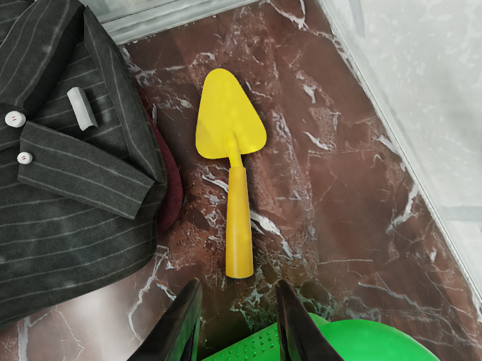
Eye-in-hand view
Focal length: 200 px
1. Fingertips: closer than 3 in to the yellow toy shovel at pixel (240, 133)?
No.
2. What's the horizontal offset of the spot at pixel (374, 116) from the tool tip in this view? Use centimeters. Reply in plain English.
Seen from the wrist camera, the spot at pixel (374, 116) is offset from the fingertips by 15.8 cm right.
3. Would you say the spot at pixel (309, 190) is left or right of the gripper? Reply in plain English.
To center on the spot at pixel (309, 190), the arm must translate right.
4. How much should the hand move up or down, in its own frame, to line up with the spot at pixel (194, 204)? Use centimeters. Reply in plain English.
The TCP, moving up or down in the tool frame to center on the spot at pixel (194, 204), needs to go 1.9 cm down.
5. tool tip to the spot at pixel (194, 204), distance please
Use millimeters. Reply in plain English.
Measured at the fingertips, my distance to the spot at pixel (194, 204) is 123 mm.
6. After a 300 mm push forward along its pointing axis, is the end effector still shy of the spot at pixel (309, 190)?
No.
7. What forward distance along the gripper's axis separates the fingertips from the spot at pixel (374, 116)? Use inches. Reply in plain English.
For the fingertips to be even with the spot at pixel (374, 116), the arm must advance 7.0 in.
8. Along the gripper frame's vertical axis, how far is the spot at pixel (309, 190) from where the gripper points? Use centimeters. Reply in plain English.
The up/down offset of the spot at pixel (309, 190) from the tool axis, in the end effector's frame, is 1.1 cm down.
